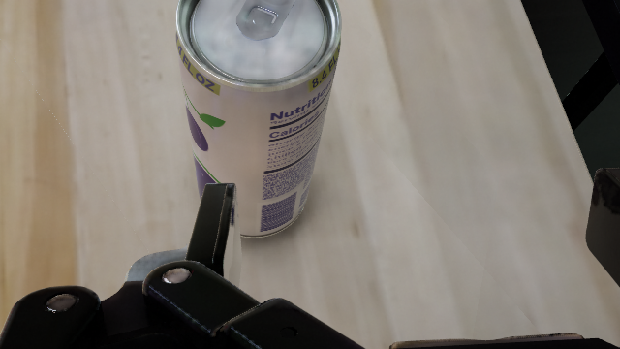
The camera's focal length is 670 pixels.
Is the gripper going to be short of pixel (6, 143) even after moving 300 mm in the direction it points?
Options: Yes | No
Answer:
No
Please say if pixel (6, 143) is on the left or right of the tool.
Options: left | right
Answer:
left
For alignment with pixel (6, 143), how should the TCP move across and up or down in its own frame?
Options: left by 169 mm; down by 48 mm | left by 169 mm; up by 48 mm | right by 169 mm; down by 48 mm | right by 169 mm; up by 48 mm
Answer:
left by 169 mm; down by 48 mm
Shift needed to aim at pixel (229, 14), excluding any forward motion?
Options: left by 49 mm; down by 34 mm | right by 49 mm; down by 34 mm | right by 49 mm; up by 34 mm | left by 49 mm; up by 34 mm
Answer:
left by 49 mm; up by 34 mm
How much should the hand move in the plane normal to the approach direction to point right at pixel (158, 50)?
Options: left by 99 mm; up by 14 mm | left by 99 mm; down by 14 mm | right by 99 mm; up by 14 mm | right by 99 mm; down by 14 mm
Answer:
left by 99 mm; down by 14 mm
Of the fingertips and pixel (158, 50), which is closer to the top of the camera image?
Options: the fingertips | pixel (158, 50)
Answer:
pixel (158, 50)
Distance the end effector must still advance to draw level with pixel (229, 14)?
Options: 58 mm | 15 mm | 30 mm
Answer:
58 mm
